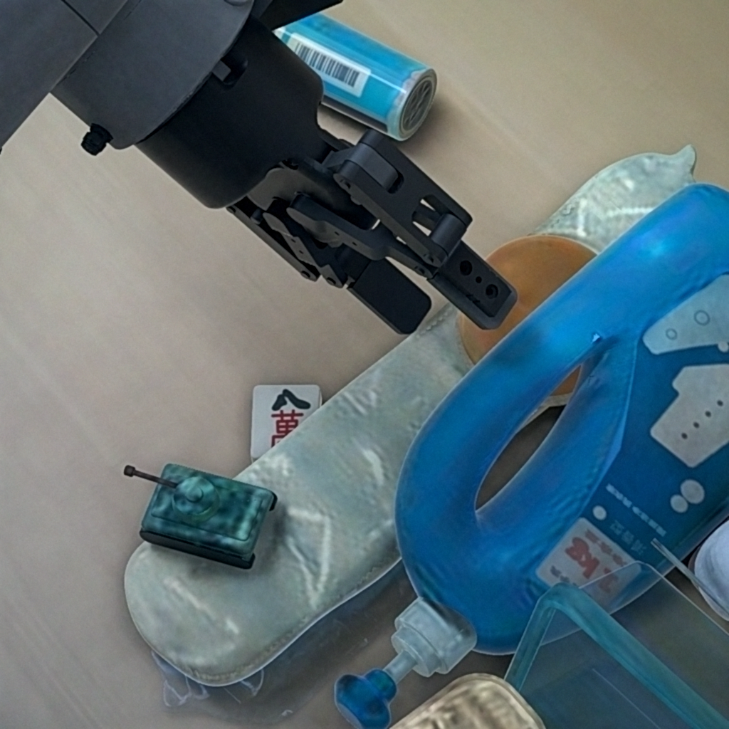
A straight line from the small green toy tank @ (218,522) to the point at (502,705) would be 0.18 m long.
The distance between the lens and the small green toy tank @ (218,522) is 0.96 m.
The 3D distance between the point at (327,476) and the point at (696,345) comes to 0.19 m.
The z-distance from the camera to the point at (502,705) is 0.85 m.
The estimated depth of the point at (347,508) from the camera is 0.98 m.
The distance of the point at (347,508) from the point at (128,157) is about 0.26 m.
